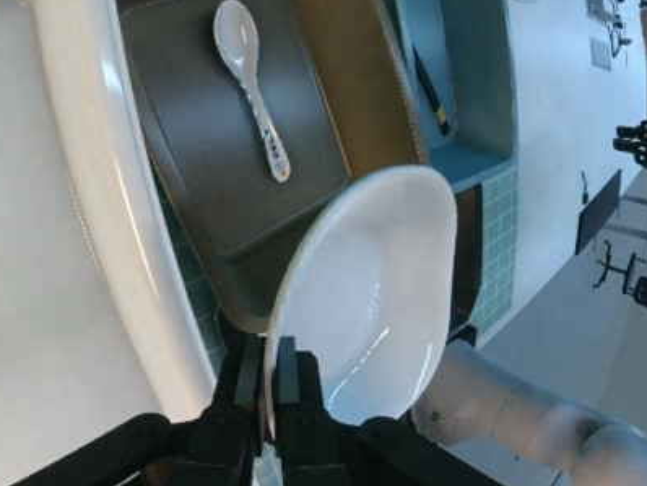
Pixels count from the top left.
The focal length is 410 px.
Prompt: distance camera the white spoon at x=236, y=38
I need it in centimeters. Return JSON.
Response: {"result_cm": 31.3}

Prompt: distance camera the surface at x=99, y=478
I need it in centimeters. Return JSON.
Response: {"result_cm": 6.6}

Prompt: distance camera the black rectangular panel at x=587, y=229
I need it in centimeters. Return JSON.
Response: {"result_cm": 110.7}

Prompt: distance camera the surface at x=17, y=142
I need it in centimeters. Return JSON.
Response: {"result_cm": 23.0}

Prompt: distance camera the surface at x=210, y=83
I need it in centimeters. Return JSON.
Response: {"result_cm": 31.3}

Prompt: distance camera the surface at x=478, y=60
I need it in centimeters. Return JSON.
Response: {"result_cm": 48.0}

